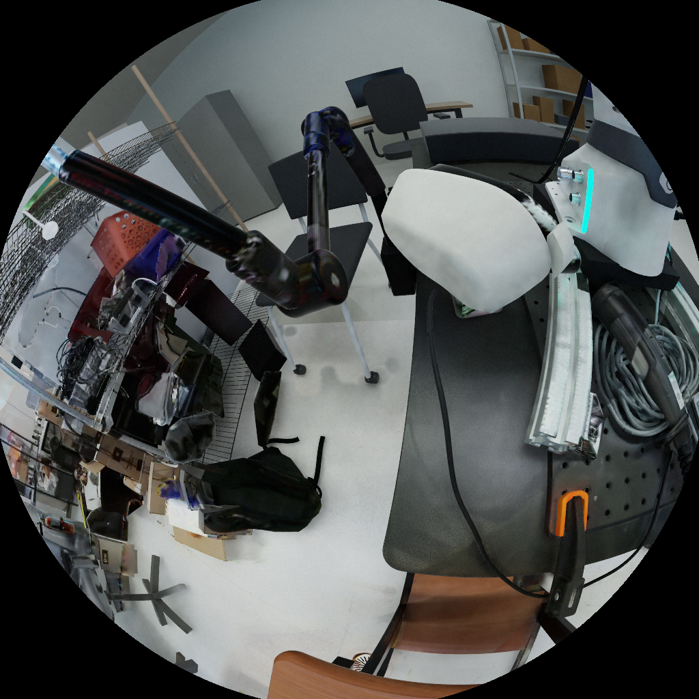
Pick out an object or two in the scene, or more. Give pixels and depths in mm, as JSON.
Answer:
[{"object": "grey cable", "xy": [611, 379], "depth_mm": 130}, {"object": "black cylinder", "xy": [623, 312], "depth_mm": 135}, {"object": "white curved shell", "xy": [465, 224], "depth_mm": 135}, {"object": "rucksack", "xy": [276, 490], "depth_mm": 805}]

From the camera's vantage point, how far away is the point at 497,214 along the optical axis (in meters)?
0.12

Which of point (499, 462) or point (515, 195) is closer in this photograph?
point (515, 195)

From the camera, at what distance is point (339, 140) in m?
0.20

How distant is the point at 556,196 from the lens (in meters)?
0.21

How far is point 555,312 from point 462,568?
0.24 metres

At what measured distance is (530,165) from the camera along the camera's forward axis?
42.0 cm

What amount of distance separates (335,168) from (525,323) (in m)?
0.93

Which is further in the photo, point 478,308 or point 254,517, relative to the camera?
point 254,517

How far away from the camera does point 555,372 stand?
14.6 centimetres

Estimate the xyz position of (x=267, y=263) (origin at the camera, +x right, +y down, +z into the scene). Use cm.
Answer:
(-4.2, -4.4, 11.8)

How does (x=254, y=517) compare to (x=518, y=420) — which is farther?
(x=254, y=517)

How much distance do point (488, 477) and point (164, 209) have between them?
284 mm

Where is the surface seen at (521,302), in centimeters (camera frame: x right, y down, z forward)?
(20.6, -5.7, 24.5)

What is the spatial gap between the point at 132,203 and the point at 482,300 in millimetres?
216

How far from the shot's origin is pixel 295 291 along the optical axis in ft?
0.46

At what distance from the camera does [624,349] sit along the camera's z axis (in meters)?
0.13

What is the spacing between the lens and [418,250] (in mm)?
194
